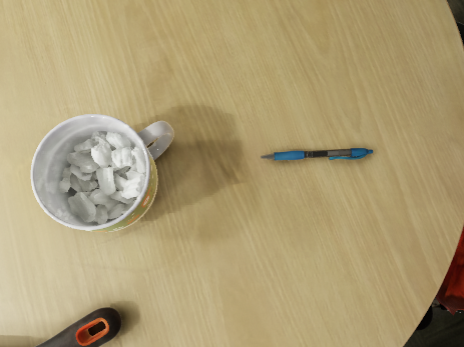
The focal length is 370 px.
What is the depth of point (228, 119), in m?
0.478
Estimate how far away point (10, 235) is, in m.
0.451
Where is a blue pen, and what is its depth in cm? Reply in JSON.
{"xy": [328, 153], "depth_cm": 46.2}
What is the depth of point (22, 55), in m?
0.489
